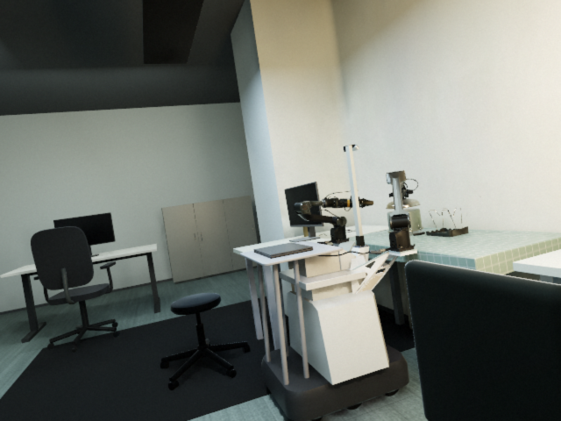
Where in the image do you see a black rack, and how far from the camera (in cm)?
(450, 233), 204.0 cm

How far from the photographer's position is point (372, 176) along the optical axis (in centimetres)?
309.1

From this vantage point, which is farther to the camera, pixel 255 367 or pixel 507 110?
pixel 255 367

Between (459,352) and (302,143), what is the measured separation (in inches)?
100.55

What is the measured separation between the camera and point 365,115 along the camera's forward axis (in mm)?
3056

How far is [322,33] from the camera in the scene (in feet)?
10.878

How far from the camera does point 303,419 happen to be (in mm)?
1720

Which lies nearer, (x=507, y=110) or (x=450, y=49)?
(x=507, y=110)

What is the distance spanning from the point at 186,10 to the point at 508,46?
1716 mm

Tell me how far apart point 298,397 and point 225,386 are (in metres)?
0.721

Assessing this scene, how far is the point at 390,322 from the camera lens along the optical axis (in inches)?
115.10

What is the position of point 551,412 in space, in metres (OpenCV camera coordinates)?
(0.492, 0.367, 0.674)

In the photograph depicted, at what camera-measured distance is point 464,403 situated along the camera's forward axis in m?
0.883

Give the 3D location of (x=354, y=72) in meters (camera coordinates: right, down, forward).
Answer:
(0.622, -1.158, 3.117)

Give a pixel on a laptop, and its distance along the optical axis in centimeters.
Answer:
(273, 253), 182.1 centimeters

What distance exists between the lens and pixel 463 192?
7.369 feet

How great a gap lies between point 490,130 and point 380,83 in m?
1.033

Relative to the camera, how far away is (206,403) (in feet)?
6.936

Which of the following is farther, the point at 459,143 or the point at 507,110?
the point at 459,143
